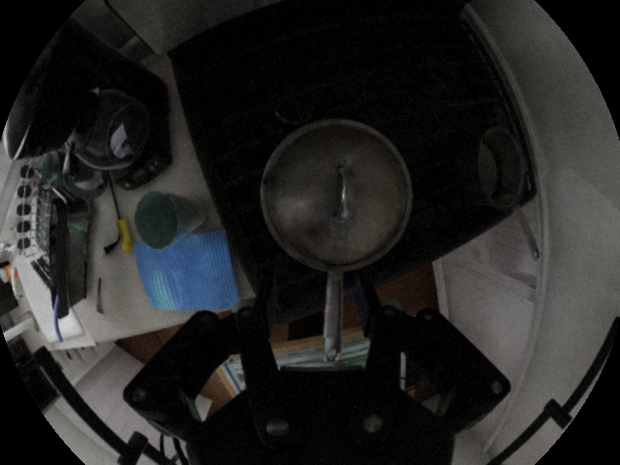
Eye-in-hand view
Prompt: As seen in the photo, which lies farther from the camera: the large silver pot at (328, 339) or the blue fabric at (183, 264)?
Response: blue fabric

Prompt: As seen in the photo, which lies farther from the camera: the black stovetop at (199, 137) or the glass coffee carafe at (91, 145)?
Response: black stovetop

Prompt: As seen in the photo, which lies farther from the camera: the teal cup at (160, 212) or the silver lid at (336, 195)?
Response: teal cup

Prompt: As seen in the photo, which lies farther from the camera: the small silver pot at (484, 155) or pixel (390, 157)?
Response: small silver pot at (484, 155)

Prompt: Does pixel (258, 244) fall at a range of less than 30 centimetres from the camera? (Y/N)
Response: N

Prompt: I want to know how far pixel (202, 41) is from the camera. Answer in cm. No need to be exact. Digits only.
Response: 27

